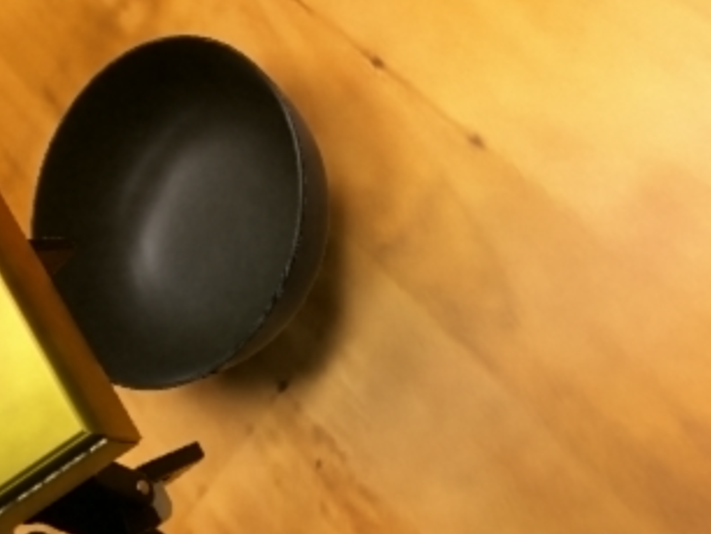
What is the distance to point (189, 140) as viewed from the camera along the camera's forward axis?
0.52 meters

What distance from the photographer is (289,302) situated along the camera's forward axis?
0.43m

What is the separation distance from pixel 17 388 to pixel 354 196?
1.061 feet

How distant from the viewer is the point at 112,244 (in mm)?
528

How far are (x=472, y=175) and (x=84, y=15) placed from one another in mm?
288

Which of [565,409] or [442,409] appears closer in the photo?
[565,409]

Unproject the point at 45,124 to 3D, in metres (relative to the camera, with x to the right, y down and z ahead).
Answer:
(-0.196, -0.090, 0.601)

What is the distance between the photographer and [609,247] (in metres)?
0.41

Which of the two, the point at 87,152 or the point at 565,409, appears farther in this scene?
the point at 87,152

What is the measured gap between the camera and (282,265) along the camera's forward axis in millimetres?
490

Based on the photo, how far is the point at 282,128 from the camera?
0.49m

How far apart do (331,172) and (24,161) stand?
0.761ft

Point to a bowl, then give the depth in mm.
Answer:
(221,163), 518 mm

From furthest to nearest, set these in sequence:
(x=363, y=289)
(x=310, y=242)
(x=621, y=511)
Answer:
1. (x=363, y=289)
2. (x=310, y=242)
3. (x=621, y=511)

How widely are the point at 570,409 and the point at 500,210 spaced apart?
9.2 centimetres

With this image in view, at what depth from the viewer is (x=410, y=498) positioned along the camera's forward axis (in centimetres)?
44.9

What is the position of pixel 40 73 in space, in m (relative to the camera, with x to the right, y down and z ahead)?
(-0.202, -0.124, 0.608)

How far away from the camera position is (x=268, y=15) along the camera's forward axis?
519mm
